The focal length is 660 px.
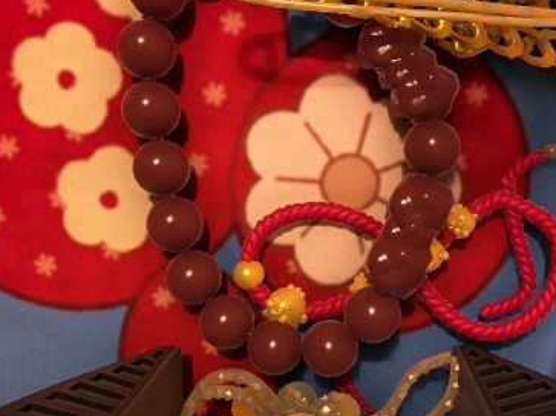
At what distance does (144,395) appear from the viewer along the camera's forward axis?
11.6 centimetres

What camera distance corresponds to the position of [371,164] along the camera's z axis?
137mm

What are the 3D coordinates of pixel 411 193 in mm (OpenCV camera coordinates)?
(25, -3, 122)

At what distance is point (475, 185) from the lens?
0.443ft

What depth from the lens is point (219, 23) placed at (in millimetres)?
137

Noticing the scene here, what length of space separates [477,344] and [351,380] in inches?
1.12

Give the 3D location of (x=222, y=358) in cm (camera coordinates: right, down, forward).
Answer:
(-1.2, 3.3, 14.6)

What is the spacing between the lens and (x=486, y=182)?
135 millimetres

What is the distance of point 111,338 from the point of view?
14.8 centimetres

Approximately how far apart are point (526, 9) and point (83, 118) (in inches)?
3.58

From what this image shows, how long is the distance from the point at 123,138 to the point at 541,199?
0.09 m

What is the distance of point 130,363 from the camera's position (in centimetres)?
13.0

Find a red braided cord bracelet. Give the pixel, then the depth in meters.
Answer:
(512, 329), 0.129 meters

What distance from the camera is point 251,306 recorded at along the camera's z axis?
14.4 centimetres
